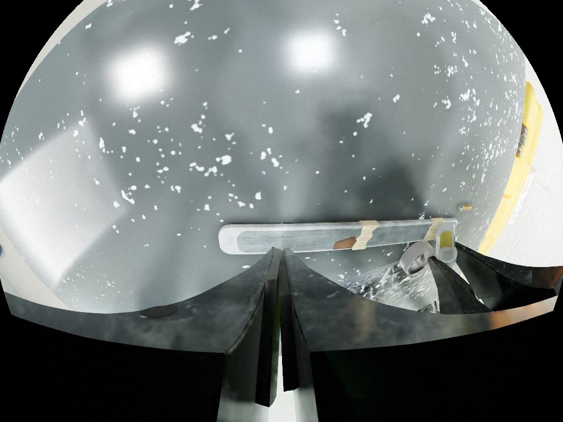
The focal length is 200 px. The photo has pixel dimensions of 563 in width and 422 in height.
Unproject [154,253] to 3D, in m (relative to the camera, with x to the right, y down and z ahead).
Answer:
(-0.082, 0.027, 0.108)

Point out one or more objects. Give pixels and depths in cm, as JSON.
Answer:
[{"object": "long flat gray bar", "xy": [242, 235], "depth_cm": 10.2}, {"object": "gray pipe ring", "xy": [419, 248], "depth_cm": 13.5}, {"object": "short hollow cylinder", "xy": [442, 250], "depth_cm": 13.2}]

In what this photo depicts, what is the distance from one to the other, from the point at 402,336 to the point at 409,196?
0.125 m

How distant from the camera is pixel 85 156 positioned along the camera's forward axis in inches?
2.59

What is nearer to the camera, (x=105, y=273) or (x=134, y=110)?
(x=134, y=110)

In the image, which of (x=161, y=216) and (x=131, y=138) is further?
(x=161, y=216)

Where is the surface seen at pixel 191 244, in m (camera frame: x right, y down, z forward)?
(-0.053, 0.020, 0.108)

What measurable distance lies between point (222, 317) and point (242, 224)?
7.9cm

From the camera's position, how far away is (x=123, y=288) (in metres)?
0.126

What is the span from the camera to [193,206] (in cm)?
9.4

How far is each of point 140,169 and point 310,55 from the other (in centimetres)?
9.1

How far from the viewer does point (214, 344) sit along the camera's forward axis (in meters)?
0.015

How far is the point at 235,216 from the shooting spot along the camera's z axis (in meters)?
0.101

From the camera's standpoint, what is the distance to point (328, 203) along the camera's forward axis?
0.105 m

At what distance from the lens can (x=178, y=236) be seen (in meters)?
0.103

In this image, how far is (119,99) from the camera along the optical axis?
0.188 feet

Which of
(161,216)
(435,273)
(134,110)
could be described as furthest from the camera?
(435,273)

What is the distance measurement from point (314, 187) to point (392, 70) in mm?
72
